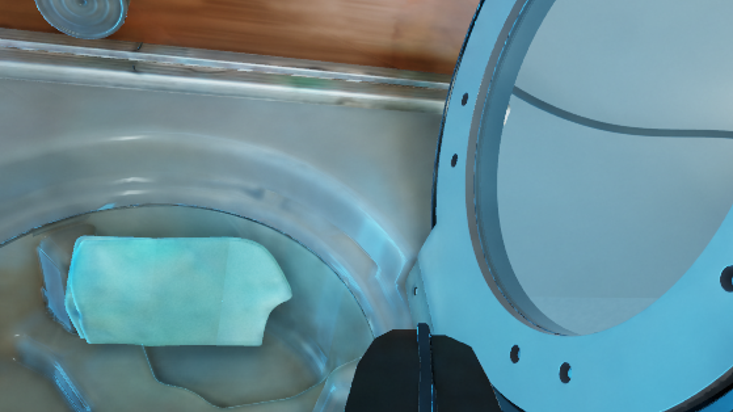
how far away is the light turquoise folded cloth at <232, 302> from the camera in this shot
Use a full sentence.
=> The camera sees the light turquoise folded cloth at <232, 302> at a depth of 0.420 meters.
